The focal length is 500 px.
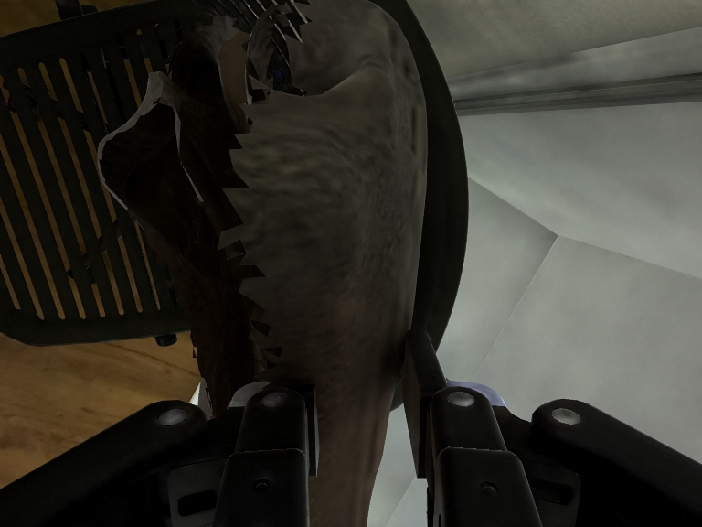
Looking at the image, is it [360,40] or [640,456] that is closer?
[640,456]

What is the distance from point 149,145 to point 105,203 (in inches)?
24.09

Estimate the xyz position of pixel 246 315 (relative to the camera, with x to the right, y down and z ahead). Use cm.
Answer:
(-4.6, 2.3, 21.8)

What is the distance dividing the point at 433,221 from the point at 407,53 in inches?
10.83

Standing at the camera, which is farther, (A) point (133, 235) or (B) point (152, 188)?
(A) point (133, 235)

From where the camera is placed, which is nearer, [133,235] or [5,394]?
[133,235]

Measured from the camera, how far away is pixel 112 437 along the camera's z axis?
85 mm

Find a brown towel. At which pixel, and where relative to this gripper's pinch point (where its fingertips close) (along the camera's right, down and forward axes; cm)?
(311, 236), offset (-1.0, -3.3, -6.2)

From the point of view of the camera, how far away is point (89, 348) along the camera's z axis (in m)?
1.204

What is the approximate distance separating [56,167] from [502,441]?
1232mm

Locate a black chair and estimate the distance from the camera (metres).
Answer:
[77, 30], 0.617 metres

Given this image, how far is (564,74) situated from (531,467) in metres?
0.517

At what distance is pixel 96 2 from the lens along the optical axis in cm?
103.0

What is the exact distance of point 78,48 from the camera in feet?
2.072

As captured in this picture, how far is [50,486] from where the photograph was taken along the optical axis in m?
0.074

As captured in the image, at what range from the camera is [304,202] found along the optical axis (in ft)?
0.256

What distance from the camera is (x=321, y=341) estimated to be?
10.0 cm

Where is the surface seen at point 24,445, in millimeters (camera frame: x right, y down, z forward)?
(-806, 448, 1221)

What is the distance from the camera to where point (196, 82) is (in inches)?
6.96
